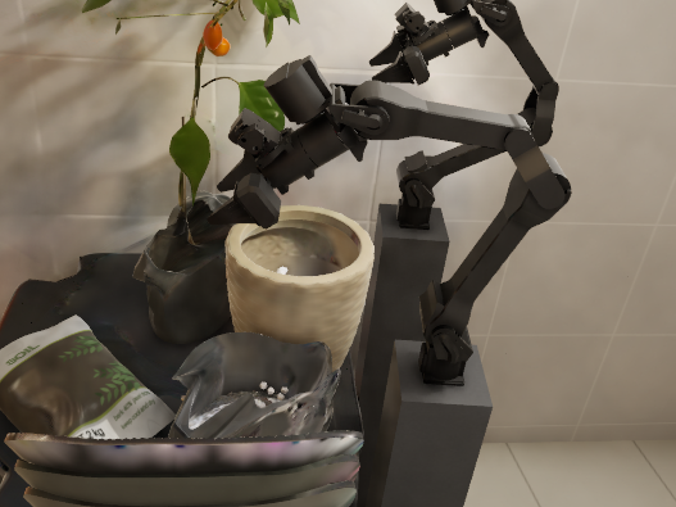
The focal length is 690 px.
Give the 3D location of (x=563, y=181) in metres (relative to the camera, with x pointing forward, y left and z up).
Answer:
(0.891, -0.290, 0.092)

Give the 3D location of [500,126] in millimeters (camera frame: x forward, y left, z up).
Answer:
(858, -203, 158)

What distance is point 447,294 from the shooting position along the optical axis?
3.344ft

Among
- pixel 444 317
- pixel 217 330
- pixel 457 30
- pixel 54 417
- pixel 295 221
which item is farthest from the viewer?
pixel 217 330

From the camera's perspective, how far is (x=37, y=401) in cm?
113.6

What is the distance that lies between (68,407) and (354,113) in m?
0.682

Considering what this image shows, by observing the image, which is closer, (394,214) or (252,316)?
(252,316)

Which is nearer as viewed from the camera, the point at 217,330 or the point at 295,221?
the point at 295,221

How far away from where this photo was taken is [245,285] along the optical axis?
3.758 ft

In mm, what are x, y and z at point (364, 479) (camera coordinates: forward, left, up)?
(1866, -72, -602)

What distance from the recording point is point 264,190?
0.839 meters

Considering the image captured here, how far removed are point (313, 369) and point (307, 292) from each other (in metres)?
0.146

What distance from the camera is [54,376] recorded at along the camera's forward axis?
1175mm

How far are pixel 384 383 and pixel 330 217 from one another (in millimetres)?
547

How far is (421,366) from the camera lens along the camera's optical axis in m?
1.093

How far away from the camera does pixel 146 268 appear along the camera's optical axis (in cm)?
124.6

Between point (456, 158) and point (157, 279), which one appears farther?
point (456, 158)

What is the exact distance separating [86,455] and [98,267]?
2.912 feet

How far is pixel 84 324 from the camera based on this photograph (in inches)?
51.76

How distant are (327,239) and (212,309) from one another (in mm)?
277

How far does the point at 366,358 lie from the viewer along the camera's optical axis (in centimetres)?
162.5

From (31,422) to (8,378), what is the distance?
107 mm

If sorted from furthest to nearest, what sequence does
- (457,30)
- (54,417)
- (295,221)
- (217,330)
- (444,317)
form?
(217,330) > (295,221) > (457,30) > (54,417) > (444,317)
